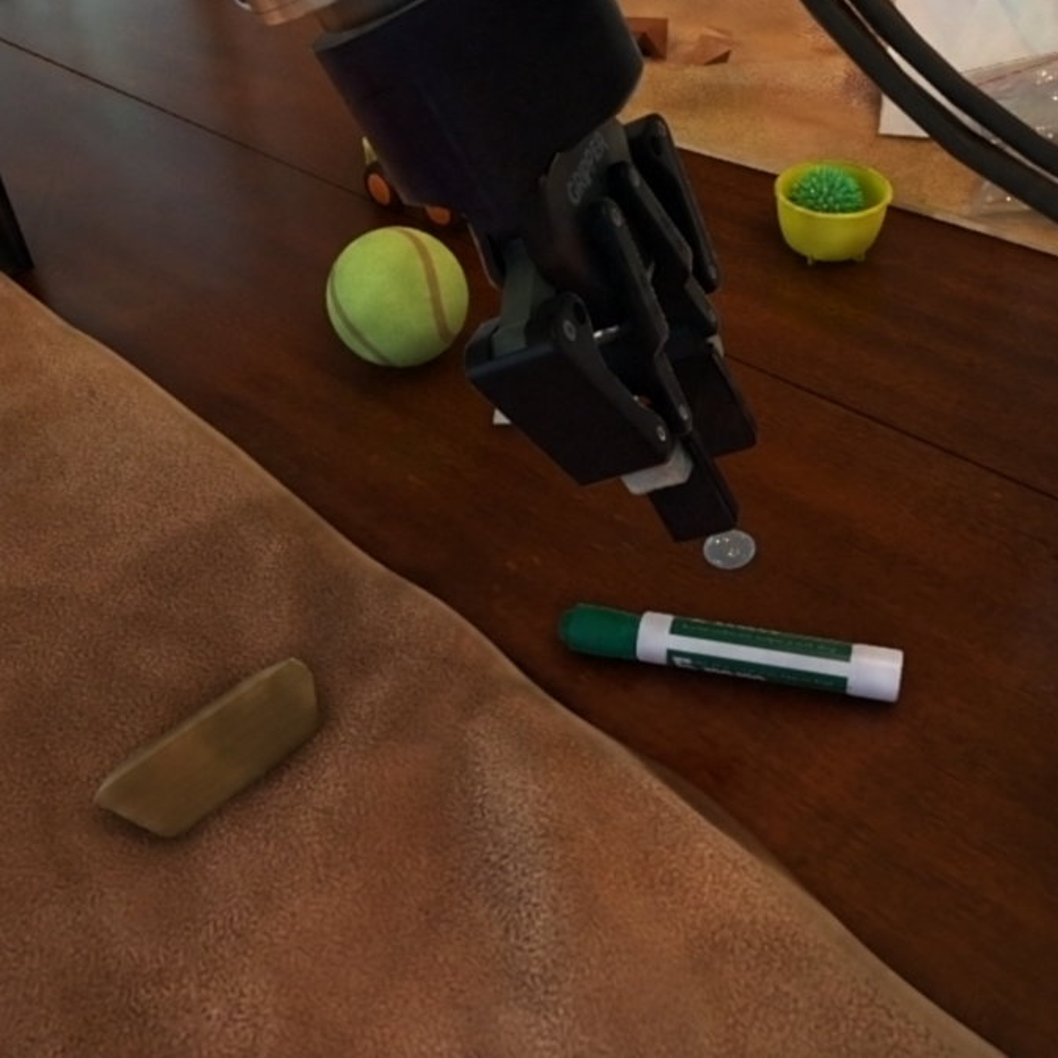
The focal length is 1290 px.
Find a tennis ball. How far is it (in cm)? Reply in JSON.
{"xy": [392, 296], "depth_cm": 56.4}
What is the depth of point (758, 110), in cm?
79.2
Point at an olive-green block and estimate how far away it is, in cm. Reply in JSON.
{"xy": [247, 741], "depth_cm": 41.9}
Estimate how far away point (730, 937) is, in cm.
37.5
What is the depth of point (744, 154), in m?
0.76
